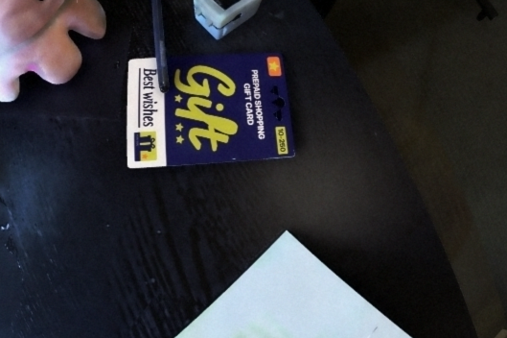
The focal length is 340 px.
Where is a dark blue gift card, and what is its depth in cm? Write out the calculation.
Position in the image: (198, 97)
Opposite edges: (204, 54), (211, 163)
Size in pixels = √((211 − 204)² + (163 − 54)²) = 109 px
Real size ≈ 9.2 cm
Depth = focal length × real size / size in pixels = 340 × 9.2 / 109 = 28.7 cm
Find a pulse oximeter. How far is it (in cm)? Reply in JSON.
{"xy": [229, 3], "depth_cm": 25.8}
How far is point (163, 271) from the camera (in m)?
0.236
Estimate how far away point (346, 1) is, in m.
1.210
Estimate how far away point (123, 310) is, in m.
0.223
